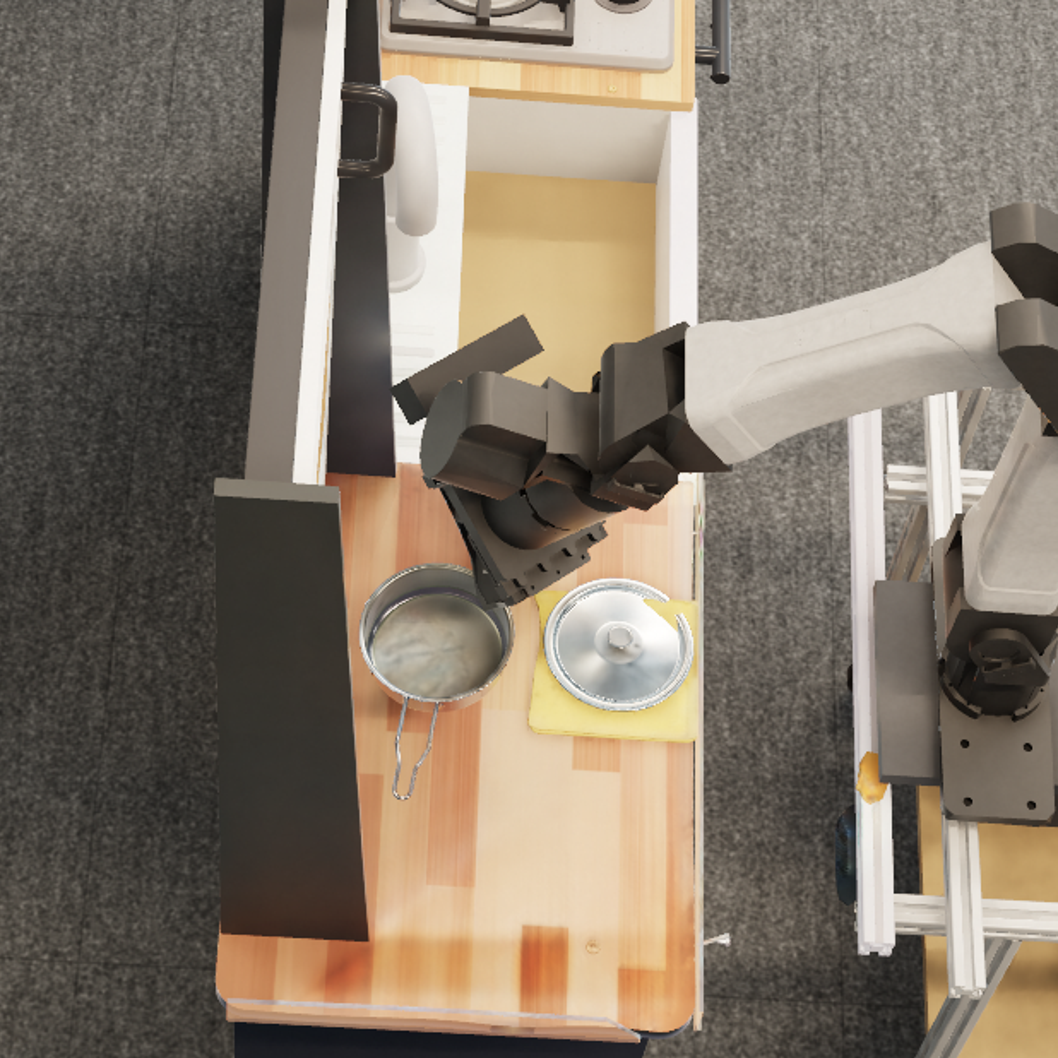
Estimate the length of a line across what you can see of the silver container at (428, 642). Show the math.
Physical span ≈ 8.0 cm
Edges: (359, 627), (463, 707)
Apparent span = √((463 - 359)² + (707 - 627)²) = 131 px
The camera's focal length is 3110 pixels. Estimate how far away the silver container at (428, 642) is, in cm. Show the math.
Depth = focal length · physical span / apparent span = 3110 · 8.0 / 131 = 189.9 cm
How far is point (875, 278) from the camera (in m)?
2.810
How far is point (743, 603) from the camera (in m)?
2.630
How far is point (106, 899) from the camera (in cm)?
244.6
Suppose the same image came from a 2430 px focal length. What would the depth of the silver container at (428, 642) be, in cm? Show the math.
Depth = focal length · physical span / apparent span = 2430 · 8.0 / 131 = 148.4 cm
